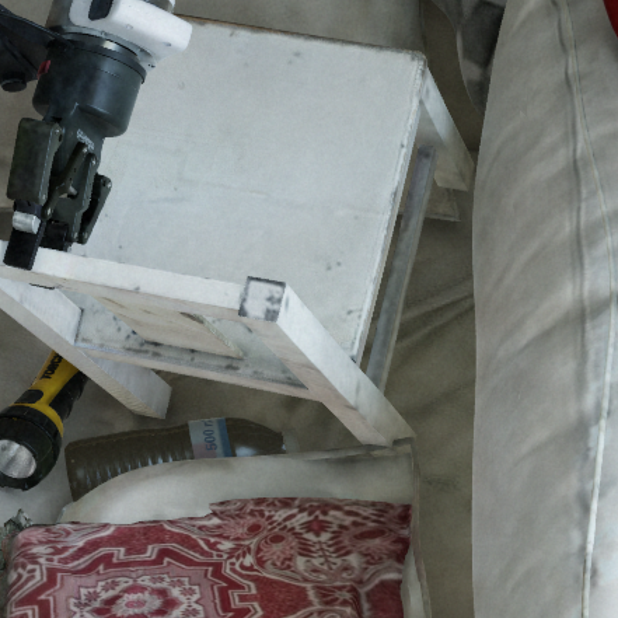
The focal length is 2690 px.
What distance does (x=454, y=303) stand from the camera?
8.341ft

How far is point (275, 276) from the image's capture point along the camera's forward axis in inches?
85.14

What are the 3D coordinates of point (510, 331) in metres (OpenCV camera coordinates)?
(0.155, 0.017, 2.065)

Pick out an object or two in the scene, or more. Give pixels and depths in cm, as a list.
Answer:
- white chair [292, 222]: 217.3 cm

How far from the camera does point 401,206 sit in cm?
260.5

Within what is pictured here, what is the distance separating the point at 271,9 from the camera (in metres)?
2.527

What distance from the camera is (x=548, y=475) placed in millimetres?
1905

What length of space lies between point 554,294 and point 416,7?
0.592 m

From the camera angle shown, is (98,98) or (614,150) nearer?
(98,98)

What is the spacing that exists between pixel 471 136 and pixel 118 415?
0.494 m

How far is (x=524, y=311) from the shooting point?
2.061 m

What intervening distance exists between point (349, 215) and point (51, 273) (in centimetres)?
31.4

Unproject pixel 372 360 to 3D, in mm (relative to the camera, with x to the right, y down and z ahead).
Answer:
(53, 44, 2278)

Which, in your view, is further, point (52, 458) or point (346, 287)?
point (52, 458)

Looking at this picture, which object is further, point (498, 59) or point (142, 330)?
point (498, 59)

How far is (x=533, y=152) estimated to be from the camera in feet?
7.085

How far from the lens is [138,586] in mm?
2171

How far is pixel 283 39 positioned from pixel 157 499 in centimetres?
39.9
